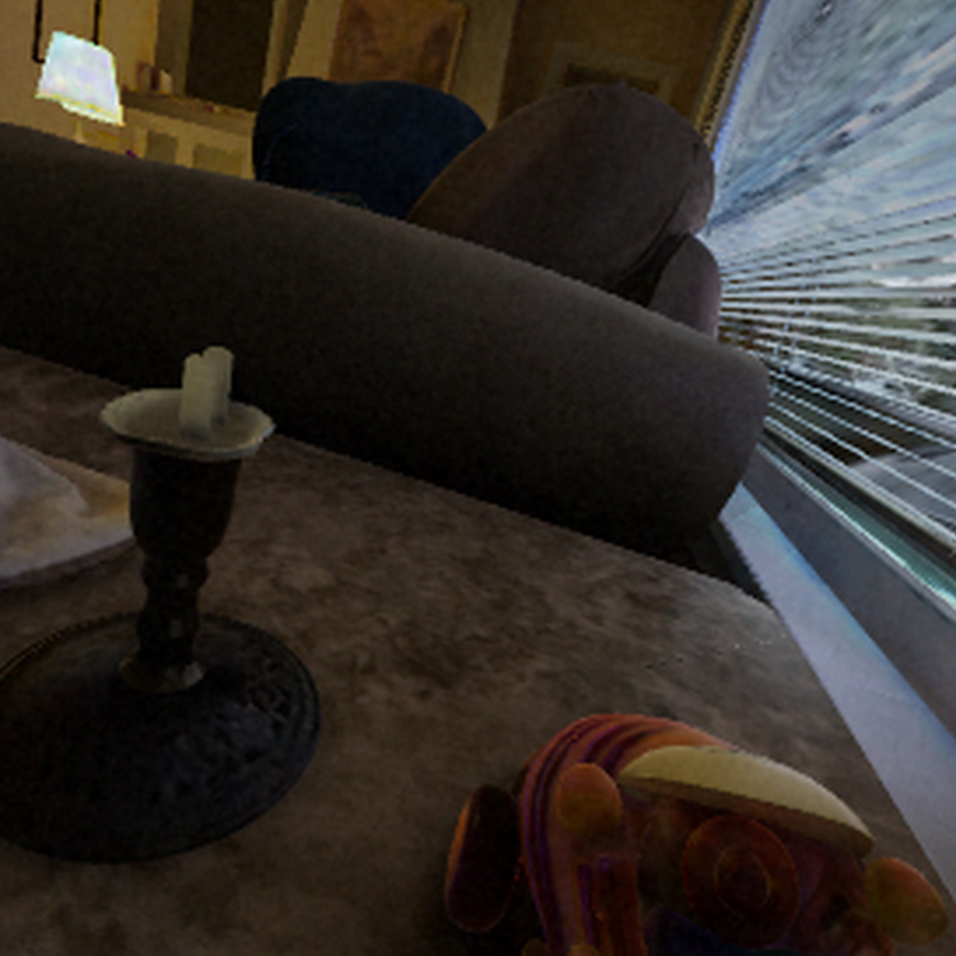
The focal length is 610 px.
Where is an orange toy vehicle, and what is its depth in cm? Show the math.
Location: (625, 817)
Edge pixels: (451, 849), (871, 849)
Span in pixels = 871 - 451 = 420 px
Real span ~ 8.4 cm
Distance = focal length * real span / span in pixels = 610 * 8.4 / 420 = 12.2 cm
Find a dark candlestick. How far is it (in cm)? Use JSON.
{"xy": [68, 768], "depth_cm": 14.6}
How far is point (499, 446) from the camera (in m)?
0.409
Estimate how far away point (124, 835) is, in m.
0.139
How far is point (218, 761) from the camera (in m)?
0.158
